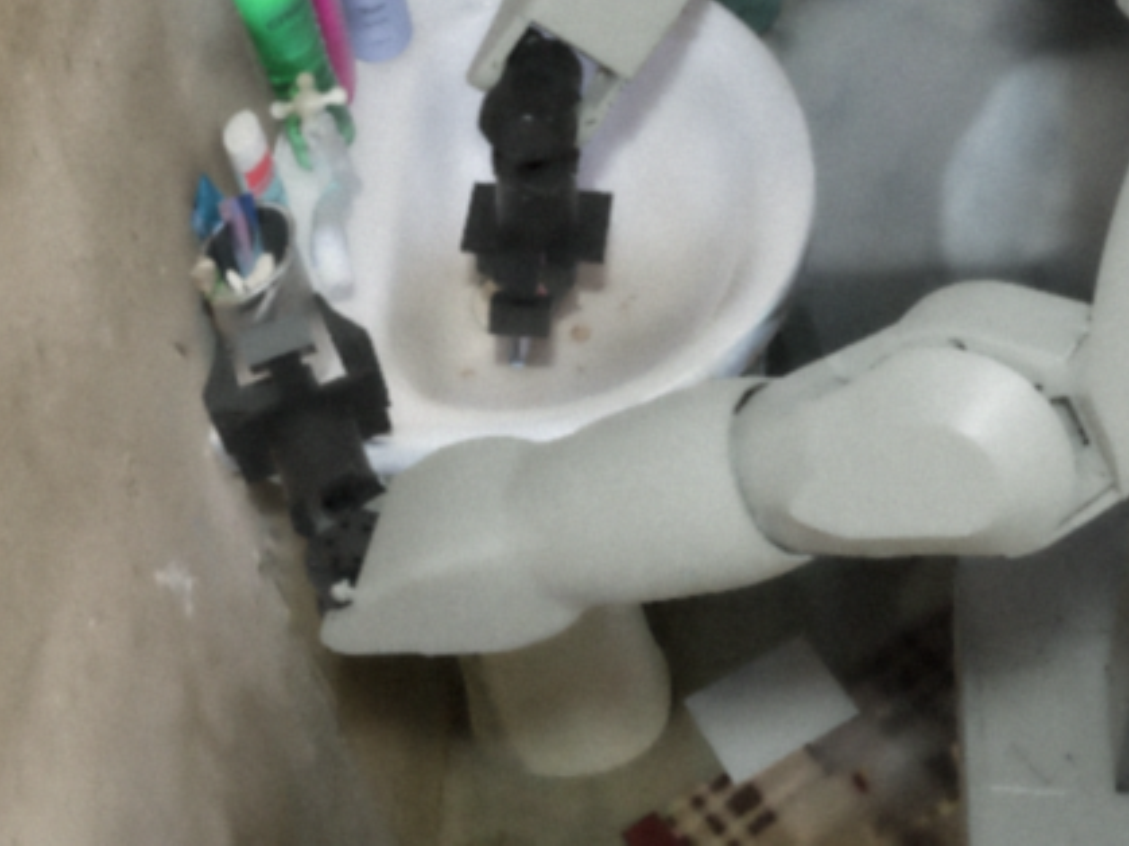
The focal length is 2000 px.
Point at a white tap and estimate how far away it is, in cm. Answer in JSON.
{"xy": [335, 235], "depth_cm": 136.3}
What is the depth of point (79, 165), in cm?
116.0
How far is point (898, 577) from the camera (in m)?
2.168
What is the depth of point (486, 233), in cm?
142.4
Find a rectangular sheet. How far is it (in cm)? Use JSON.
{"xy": [726, 726], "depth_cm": 208.5}
